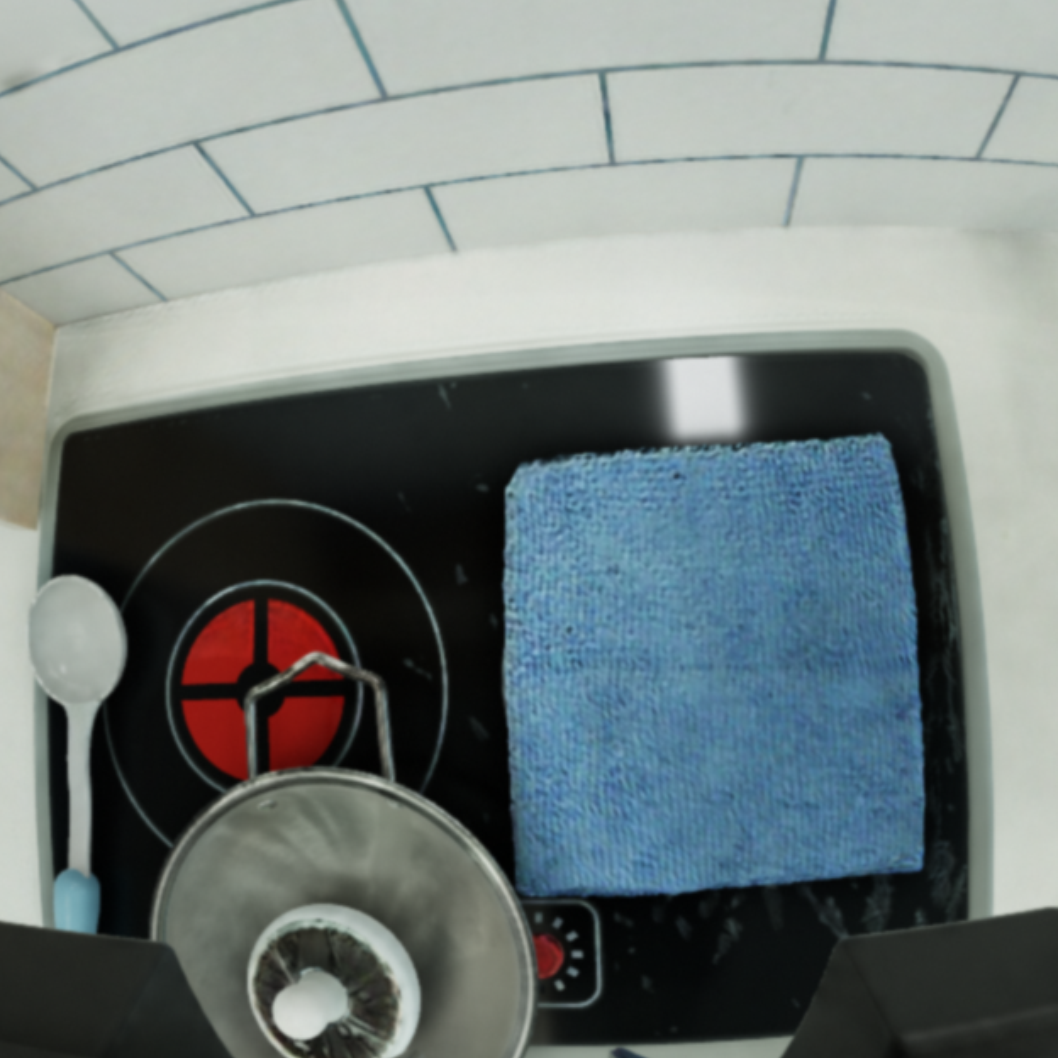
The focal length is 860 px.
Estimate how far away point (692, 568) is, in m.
0.208
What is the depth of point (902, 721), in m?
0.195
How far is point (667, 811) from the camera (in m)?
0.201
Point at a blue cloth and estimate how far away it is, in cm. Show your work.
Pixel: (706, 672)
Endpoints: (696, 447), (725, 886)
Span in the image = √((725 - 696)² + (886 - 447)²) = 440 px
Real span ≈ 10.8 cm
Distance from the camera = focal length × real span / span in the image = 860 × 10.8 / 440 = 21.1 cm
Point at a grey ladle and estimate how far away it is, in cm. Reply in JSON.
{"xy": [83, 645], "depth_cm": 23.8}
